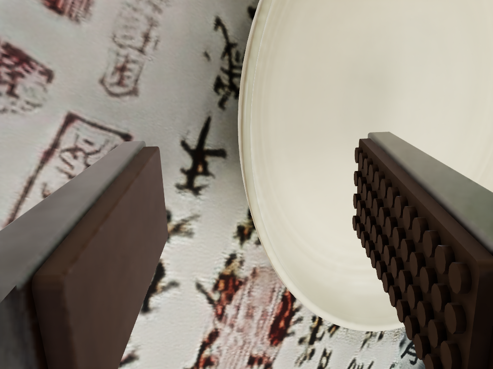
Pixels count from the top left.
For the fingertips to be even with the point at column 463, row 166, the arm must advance 14.5 cm.
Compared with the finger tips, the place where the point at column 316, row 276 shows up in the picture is lower.
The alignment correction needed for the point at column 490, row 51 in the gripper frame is 11.7 cm to the right and 1.9 cm up.
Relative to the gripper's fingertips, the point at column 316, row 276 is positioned 2.5 cm to the right, 6.5 cm down and 7.9 cm forward.
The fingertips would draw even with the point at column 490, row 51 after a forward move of 15.2 cm.
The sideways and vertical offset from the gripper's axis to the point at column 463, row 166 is 10.9 cm to the right and 3.8 cm down.
